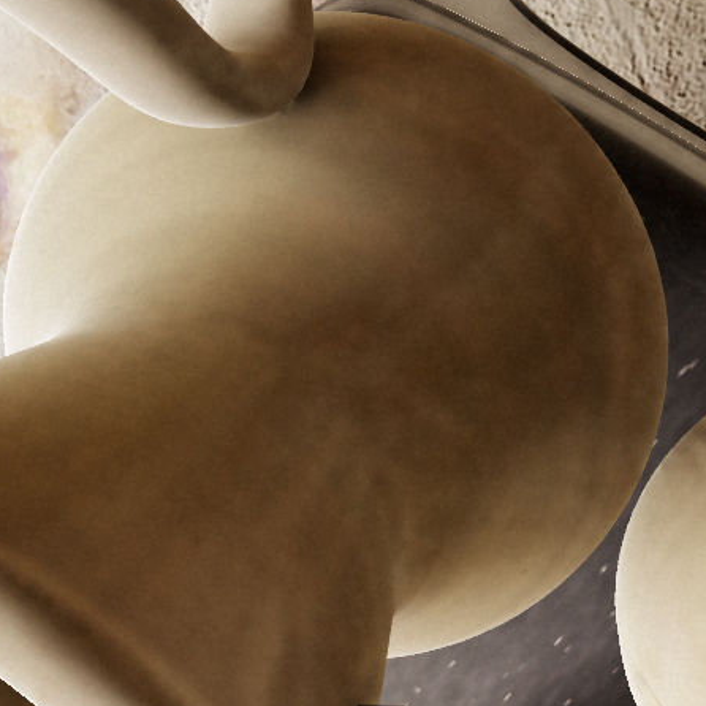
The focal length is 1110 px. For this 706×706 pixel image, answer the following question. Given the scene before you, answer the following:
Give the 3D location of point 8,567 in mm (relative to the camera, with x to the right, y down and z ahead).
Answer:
(-29, 18, 94)

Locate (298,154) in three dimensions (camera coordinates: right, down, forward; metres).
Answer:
(-0.011, -0.038, 0.215)

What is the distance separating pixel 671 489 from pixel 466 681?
16.1 centimetres

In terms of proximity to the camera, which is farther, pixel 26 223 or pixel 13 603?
pixel 26 223

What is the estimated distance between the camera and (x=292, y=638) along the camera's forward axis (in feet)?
0.41

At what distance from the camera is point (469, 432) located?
0.21 metres

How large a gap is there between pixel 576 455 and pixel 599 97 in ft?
0.61

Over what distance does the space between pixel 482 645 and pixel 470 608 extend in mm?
198

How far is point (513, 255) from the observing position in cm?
21.7

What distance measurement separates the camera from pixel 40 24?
0.15 meters

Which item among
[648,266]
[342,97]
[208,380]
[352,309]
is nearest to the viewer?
[208,380]

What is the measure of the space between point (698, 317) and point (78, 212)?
0.22m

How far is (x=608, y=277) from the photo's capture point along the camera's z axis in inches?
9.01

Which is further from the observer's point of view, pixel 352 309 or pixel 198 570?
pixel 352 309

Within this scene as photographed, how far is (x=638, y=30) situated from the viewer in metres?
0.60

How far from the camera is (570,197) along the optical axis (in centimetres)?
22.7

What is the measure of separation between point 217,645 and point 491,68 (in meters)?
0.16

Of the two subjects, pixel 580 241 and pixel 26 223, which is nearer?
pixel 580 241

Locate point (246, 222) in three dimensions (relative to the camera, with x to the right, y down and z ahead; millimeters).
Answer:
(-20, -25, 208)

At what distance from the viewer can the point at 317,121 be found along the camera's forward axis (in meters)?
0.22

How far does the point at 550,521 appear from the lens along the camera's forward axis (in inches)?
9.29

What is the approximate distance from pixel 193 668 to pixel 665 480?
9.73 inches

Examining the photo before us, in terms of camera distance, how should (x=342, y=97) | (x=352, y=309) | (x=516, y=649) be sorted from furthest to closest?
(x=516, y=649), (x=342, y=97), (x=352, y=309)
